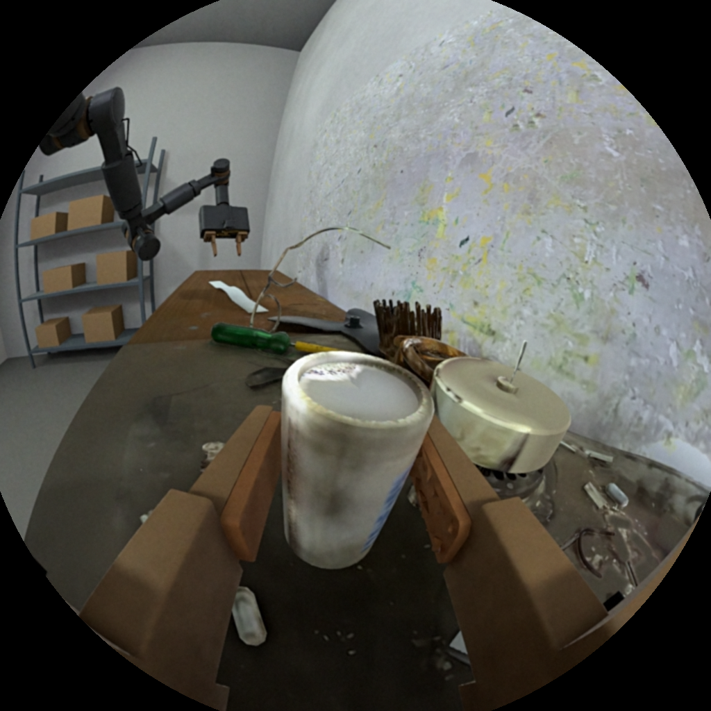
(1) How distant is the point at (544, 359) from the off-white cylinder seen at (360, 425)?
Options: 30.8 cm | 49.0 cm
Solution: 30.8 cm
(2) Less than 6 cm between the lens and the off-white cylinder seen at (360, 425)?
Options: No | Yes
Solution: Yes
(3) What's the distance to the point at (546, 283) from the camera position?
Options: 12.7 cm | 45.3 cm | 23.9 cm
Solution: 23.9 cm
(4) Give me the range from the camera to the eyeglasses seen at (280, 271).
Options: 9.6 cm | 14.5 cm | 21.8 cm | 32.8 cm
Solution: 32.8 cm
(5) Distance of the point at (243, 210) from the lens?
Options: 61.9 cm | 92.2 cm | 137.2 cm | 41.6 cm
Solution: 61.9 cm
